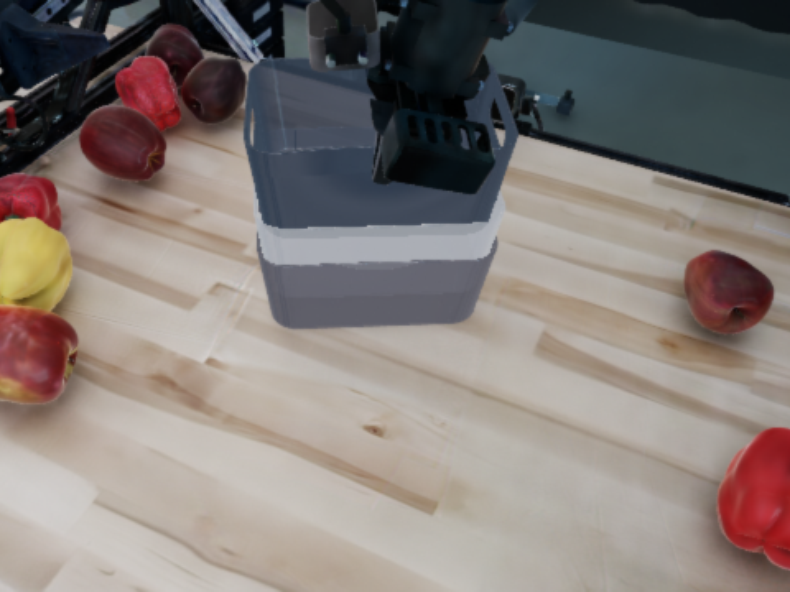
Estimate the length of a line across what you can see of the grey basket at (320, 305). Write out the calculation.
Physical size ≈ 18.0 cm
Opposite edges: (263, 280), (483, 283)
Size in pixels = √((483 − 263)² + (283 − 280)²) = 220 px
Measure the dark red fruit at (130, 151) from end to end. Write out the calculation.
Physical size ≈ 8.4 cm
Opposite edges: (92, 113), (152, 174)
Size in pixels = √((152 − 92)² + (174 − 113)²) = 86 px
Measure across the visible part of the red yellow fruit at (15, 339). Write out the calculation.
Physical size ≈ 7.2 cm
Opposite edges: (6, 401), (21, 306)
Size in pixels = √((21 − 6)² + (401 − 306)²) = 96 px
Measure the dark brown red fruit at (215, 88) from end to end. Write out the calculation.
Physical size ≈ 7.8 cm
Opposite edges: (191, 113), (240, 64)
Size in pixels = √((240 − 191)² + (113 − 64)²) = 69 px
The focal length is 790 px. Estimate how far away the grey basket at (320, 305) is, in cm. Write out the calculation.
Distance from the camera = focal length × physical size ÷ size in pixels = 790 × 18.0 ÷ 220 = 64.6 cm
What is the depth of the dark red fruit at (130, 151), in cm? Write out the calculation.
Distance from the camera = focal length × physical size ÷ size in pixels = 790 × 8.4 ÷ 86 = 77.2 cm
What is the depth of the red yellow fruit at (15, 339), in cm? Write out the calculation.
Distance from the camera = focal length × physical size ÷ size in pixels = 790 × 7.2 ÷ 96 = 59.2 cm
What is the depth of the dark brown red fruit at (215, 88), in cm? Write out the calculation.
Distance from the camera = focal length × physical size ÷ size in pixels = 790 × 7.8 ÷ 69 = 89.3 cm
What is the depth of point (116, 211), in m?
0.80
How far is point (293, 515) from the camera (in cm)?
55.8
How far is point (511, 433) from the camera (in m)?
0.61
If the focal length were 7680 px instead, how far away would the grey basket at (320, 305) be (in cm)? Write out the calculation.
Distance from the camera = focal length × physical size ÷ size in pixels = 7680 × 18.0 ÷ 220 = 628.4 cm
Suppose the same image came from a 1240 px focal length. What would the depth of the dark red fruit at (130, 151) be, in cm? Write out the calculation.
Distance from the camera = focal length × physical size ÷ size in pixels = 1240 × 8.4 ÷ 86 = 121.1 cm
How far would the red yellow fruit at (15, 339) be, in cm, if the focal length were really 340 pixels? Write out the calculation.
Distance from the camera = focal length × physical size ÷ size in pixels = 340 × 7.2 ÷ 96 = 25.5 cm
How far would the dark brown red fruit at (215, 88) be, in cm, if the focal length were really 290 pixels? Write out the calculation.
Distance from the camera = focal length × physical size ÷ size in pixels = 290 × 7.8 ÷ 69 = 32.8 cm
